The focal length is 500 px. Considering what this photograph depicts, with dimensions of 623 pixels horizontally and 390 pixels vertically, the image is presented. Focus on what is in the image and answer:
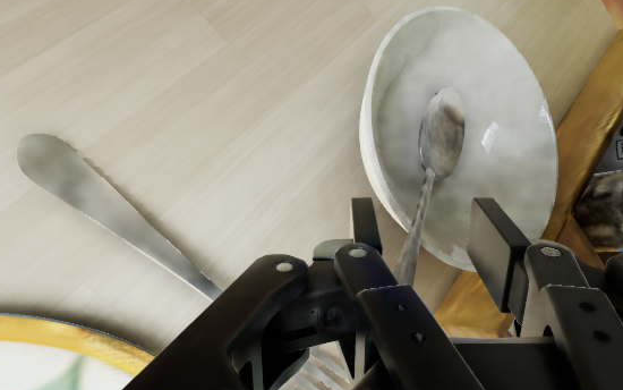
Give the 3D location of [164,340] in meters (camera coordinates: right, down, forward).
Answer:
(-0.064, 0.064, 0.222)

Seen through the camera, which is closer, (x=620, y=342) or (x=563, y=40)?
(x=620, y=342)

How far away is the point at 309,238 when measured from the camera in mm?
264

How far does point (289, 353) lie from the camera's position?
0.124 meters

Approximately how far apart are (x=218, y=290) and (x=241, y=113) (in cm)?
8.9

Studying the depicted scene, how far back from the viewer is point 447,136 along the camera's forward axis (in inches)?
11.83

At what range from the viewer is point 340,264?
120 millimetres

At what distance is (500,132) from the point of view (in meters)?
0.309

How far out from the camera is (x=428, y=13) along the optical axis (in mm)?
255

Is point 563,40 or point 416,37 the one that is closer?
point 416,37

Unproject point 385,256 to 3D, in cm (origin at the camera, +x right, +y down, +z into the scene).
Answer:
(4.3, 3.6, 28.7)

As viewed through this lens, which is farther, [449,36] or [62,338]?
[449,36]

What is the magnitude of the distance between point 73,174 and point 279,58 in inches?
4.70

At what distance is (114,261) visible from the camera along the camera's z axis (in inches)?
8.50

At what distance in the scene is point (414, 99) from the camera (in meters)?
0.301

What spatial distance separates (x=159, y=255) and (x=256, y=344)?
0.123 meters

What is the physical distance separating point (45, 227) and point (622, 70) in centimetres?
41.6
